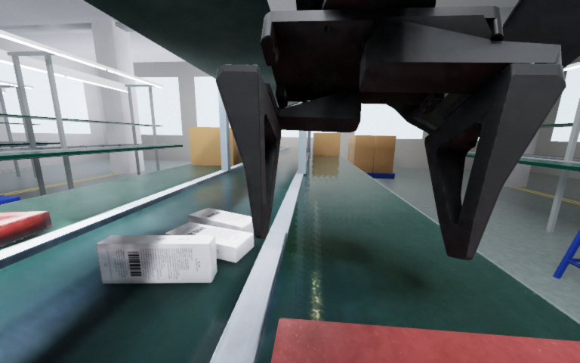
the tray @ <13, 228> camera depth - 40.9 centimetres
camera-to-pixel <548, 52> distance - 8.4 centimetres
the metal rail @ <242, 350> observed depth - 21.6 centimetres
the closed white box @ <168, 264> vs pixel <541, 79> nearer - pixel <541, 79>
